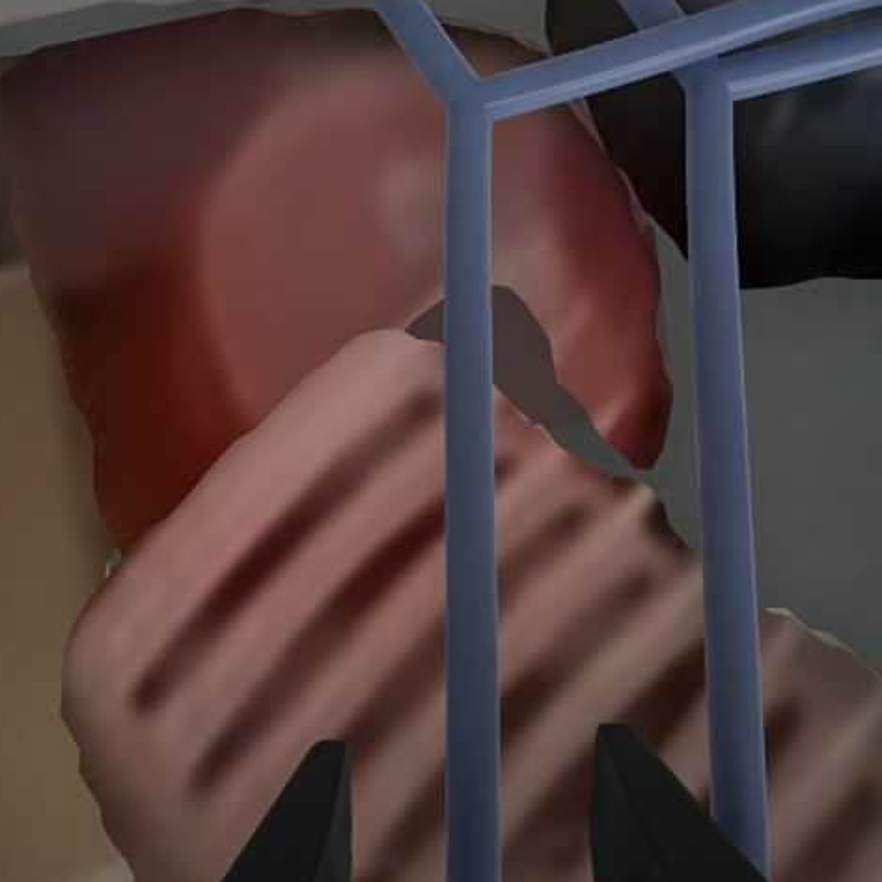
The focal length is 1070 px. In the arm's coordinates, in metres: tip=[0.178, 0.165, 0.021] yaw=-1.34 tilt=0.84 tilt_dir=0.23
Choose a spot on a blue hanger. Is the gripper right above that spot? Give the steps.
Blue hanger: at (463, 192)
Going straight down, the gripper lands at: (469, 785)
Offset right in the picture ≈ 0.000 m
Offset up in the picture ≈ 0.066 m
Picture right, in the arm's axes = (cos(yaw), sin(yaw)) = (cos(-1.34), sin(-1.34)) = (0.229, -0.973)
Picture up, in the arm's axes = (-sin(yaw), cos(yaw)) = (0.973, 0.229)
Move = offset right · picture right + offset up · picture up = 0.000 · (0.229, -0.973) + 0.066 · (0.973, 0.229) = (0.064, 0.015) m
Target = tip + move = (0.178, 0.165) + (0.064, 0.015) = (0.242, 0.180) m
Distance to move = √(0.064² + 0.015²) = 0.066 m
Lined up (within 0.02 m)? 0.066 ≥ 0.02, so no
